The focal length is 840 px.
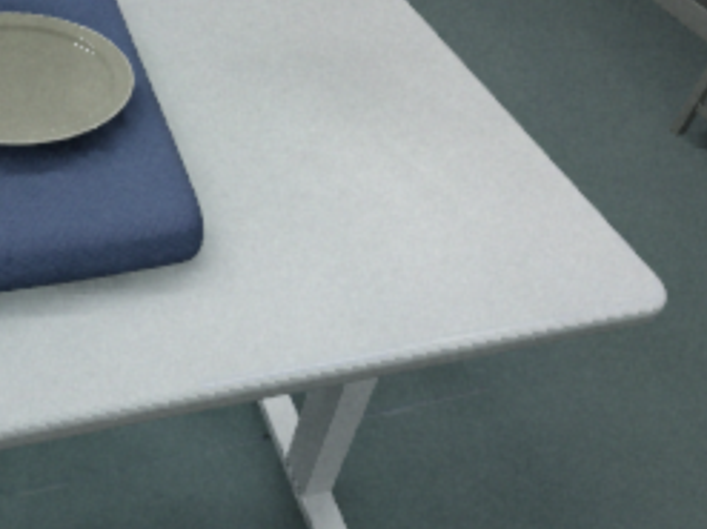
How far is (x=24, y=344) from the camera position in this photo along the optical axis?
1.833 ft

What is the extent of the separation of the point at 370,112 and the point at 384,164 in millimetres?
83

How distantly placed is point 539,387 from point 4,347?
1.25 m

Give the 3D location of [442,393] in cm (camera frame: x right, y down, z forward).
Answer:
(15.5, 23.3, 157.8)

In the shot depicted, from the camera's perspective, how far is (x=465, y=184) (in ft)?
2.65

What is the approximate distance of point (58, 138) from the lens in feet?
2.02

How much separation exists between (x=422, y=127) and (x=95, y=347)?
42.7cm

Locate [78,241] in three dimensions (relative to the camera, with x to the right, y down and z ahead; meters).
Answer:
(-0.198, -0.017, 0.584)

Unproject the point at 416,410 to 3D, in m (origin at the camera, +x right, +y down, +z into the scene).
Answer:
(0.106, 0.258, 1.535)

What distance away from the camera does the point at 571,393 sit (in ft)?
5.43

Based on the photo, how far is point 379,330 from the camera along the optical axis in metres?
0.65

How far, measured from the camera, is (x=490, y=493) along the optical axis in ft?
4.77

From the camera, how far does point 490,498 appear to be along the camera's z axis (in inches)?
56.90

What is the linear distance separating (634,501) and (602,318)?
35.87 inches

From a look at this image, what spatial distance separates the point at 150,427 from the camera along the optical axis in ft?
4.50

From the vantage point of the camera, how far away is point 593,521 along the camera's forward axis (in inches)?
57.71
